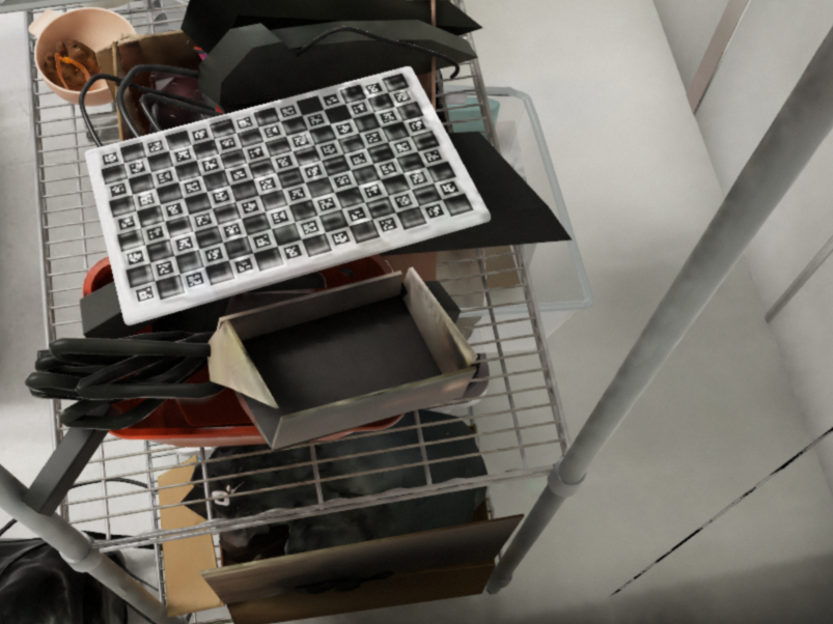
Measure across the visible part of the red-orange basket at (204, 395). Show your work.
Real size ≈ 31.9 cm
Edge pixels: (64, 425), (456, 321)
Size in the image = sqrt((456 - 64)^2 + (425 - 321)^2) = 406 px
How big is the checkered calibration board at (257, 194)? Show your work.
Real size ≈ 29.5 cm
Edge pixels: (104, 239), (450, 140)
Size in the image = sqrt((450 - 104)^2 + (239 - 140)^2) = 360 px
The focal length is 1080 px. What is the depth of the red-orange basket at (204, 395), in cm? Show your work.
Distance from the camera = focal length * real size / size in the image = 1080 * 31.9 / 406 = 84.9 cm
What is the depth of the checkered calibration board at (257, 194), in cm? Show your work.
Distance from the camera = focal length * real size / size in the image = 1080 * 29.5 / 360 = 88.5 cm
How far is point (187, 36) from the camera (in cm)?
106.3
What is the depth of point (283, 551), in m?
1.55
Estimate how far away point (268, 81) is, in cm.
100.3
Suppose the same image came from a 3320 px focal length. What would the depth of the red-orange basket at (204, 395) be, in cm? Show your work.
Distance from the camera = focal length * real size / size in the image = 3320 * 31.9 / 406 = 260.9 cm
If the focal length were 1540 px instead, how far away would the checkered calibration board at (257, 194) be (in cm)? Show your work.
Distance from the camera = focal length * real size / size in the image = 1540 * 29.5 / 360 = 126.2 cm
